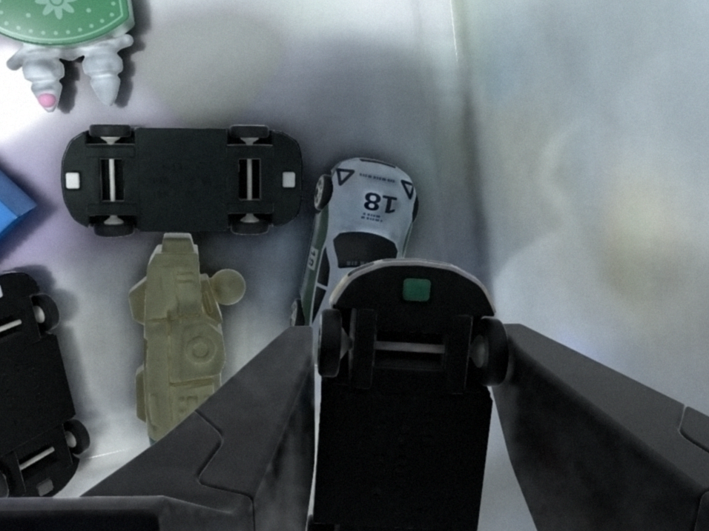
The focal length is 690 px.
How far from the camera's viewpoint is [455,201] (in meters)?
0.207

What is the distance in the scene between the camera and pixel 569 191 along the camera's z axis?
16.0 centimetres

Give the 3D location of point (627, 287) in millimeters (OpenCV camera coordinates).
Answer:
(57, 4, 147)

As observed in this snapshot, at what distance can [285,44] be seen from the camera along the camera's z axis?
184mm

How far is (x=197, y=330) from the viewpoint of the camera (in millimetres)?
176

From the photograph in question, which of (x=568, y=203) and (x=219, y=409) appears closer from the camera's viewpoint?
(x=219, y=409)

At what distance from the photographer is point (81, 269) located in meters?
0.184

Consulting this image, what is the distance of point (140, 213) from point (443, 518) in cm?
10.5

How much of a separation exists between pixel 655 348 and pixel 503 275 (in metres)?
0.064

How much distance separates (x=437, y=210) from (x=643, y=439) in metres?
0.138

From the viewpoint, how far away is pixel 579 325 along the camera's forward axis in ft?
0.554

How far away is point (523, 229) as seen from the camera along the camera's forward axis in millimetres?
186

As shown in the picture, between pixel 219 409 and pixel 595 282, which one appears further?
pixel 595 282

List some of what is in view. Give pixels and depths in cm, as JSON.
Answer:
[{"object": "upturned dark toy car", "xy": [403, 432], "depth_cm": 10.6}, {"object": "khaki toy", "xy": [170, 354], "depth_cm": 17.6}, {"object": "green toy", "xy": [69, 18], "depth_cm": 15.5}]

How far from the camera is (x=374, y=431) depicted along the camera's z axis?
106 millimetres

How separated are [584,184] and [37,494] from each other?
154 mm

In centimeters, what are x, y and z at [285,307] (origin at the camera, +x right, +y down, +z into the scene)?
(-2.0, 1.2, 20.0)

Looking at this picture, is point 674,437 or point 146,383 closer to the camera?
point 674,437
